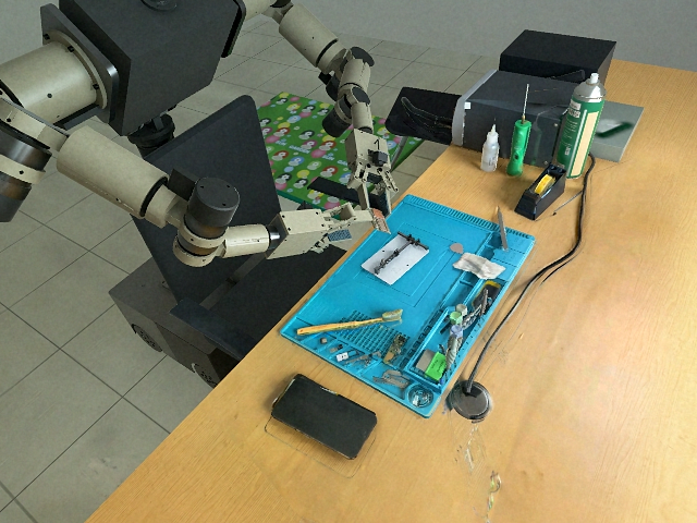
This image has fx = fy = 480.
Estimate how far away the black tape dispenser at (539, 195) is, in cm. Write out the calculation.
Actual size ≈ 14.0 cm
Endpoints: (521, 215), (565, 169)
Size in the image = √((565 − 521)² + (215 − 169)²) = 64 px
Depth = focal length × actual size ÷ size in the image = 480 × 14.0 ÷ 64 = 105.0 cm
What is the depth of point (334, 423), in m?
0.725
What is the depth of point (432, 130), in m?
1.536
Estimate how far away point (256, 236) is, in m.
0.715
